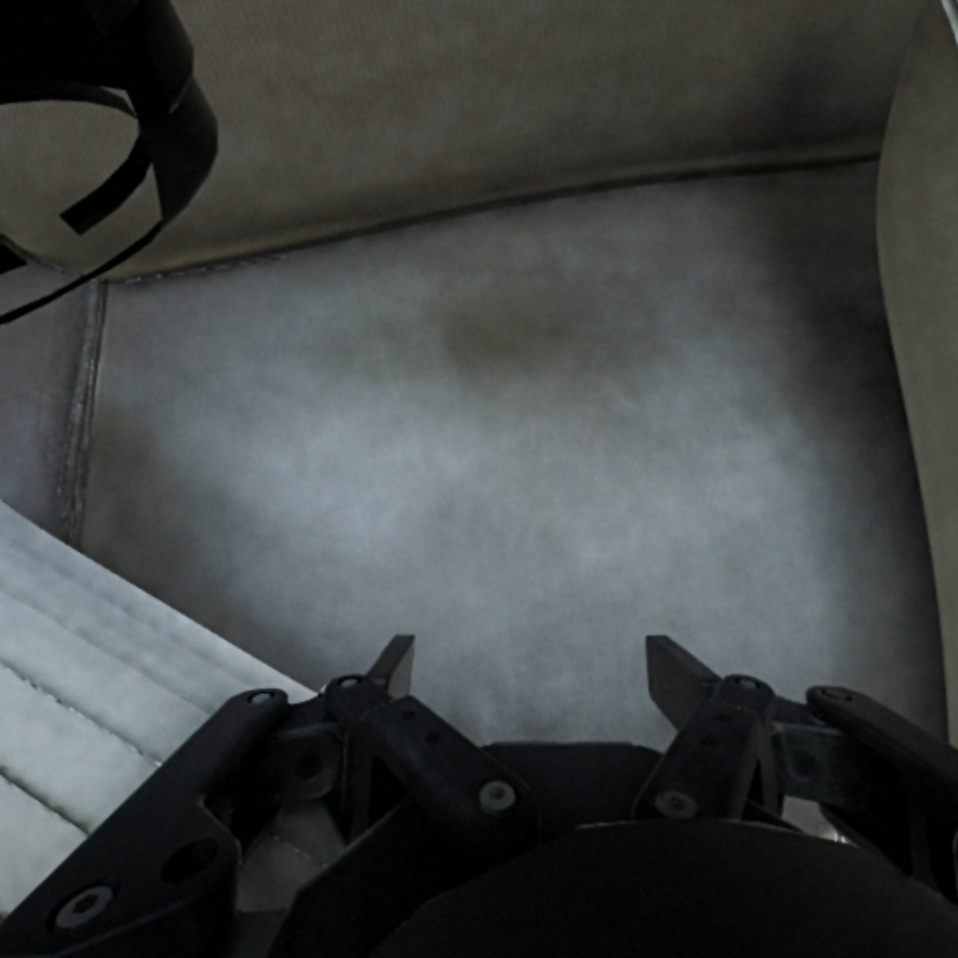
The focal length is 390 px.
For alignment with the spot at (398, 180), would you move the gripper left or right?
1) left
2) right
1)
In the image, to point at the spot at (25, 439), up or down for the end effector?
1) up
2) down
1)
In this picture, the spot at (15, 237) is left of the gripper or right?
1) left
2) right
1)
